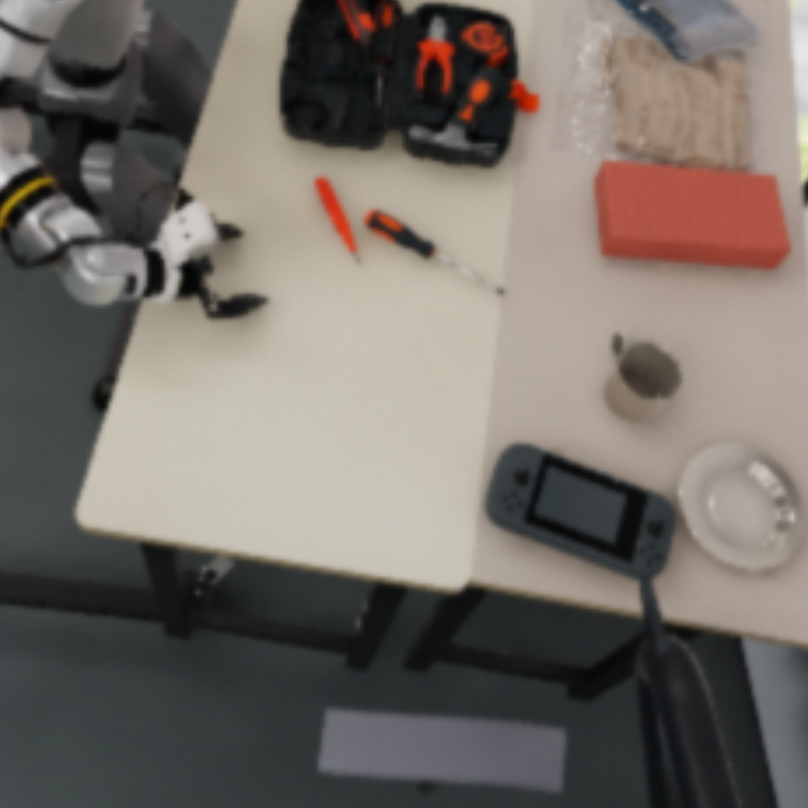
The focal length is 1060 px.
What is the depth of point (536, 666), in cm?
164.4
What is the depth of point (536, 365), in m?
1.175
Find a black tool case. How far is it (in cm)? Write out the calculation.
Pixel: (337, 85)
Opposite edges: (287, 59), (538, 97)
Size in the image = sqrt((538 - 287)^2 + (97 - 59)^2) = 254 px
Actual size ≈ 32.5 cm
Distance from the camera = focal length * actual size / size in the image = 1060 * 32.5 / 254 = 135.6 cm
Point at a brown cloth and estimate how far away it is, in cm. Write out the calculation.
Pixel: (711, 106)
Opposite edges: (559, 53), (775, 86)
Size in the image = sqrt((775 - 559)^2 + (86 - 53)^2) = 219 px
Actual size ≈ 29.7 cm
Distance from the camera = focal length * actual size / size in the image = 1060 * 29.7 / 219 = 143.8 cm
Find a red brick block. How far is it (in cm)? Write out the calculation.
Pixel: (634, 222)
Opposite edges: (598, 207), (782, 222)
Size in the image = sqrt((782 - 598)^2 + (222 - 207)^2) = 185 px
Actual size ≈ 22.8 cm
Distance from the camera = focal length * actual size / size in the image = 1060 * 22.8 / 185 = 130.6 cm
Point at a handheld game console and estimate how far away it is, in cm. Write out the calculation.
Pixel: (561, 508)
Opposite edges: (490, 476), (671, 546)
Size in the image = sqrt((671 - 490)^2 + (546 - 476)^2) = 194 px
Actual size ≈ 19.3 cm
Distance from the camera = focal length * actual size / size in the image = 1060 * 19.3 / 194 = 105.5 cm
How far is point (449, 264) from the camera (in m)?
1.214
